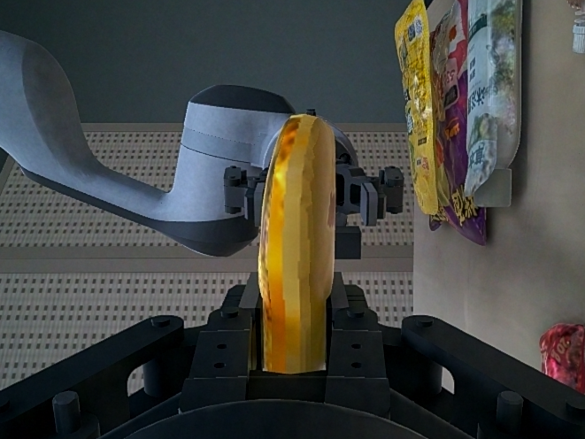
Estimate how far from the lens the yellow biscuit packet at column 311, row 177 is. Answer: 6.0 in
I want to know how far the point at column 208, row 377 is from the camera. Answer: 4.6 in
Depth of the yellow green plum snack bag at column 421, row 152 from the viewer? Answer: 25.4 in
Which sits closer to the camera, the point at column 459, row 377 or the point at column 554, row 242, in this frame? Answer: the point at column 459, row 377
